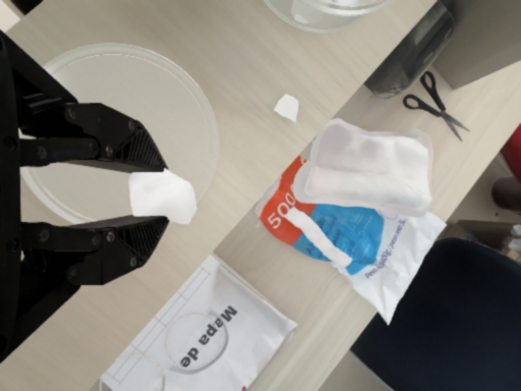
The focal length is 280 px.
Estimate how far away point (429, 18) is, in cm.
47.3
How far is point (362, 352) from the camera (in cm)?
58.7
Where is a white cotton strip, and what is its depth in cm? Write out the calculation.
Position in the image: (321, 241)
Edges: (289, 209), (347, 265)
Span in the image = √((347 − 289)² + (265 − 209)²) = 81 px
Actual span ≈ 14.6 cm
Depth = focal length × actual span ÷ span in the image = 280 × 14.6 ÷ 81 = 50.5 cm
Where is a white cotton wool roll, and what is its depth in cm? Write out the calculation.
Position in the image: (403, 173)
Edges: (361, 206), (370, 131)
Span in the image = √((370 − 361)² + (206 − 131)²) = 76 px
Actual span ≈ 14.4 cm
Depth = focal length × actual span ÷ span in the image = 280 × 14.4 ÷ 76 = 53.1 cm
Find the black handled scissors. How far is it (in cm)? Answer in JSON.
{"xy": [432, 89], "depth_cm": 59.2}
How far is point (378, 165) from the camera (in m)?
0.52
